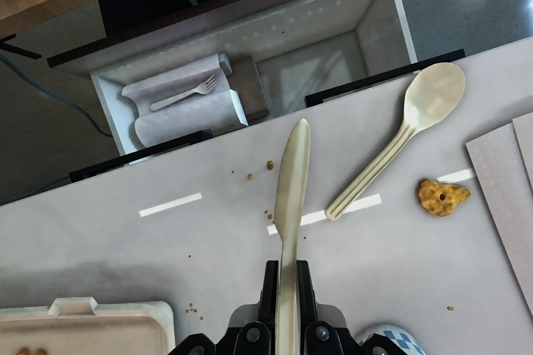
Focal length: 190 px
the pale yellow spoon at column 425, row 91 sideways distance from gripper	10.6 cm to the right
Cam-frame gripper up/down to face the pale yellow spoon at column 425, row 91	up
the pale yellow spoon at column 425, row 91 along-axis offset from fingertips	4.6 cm
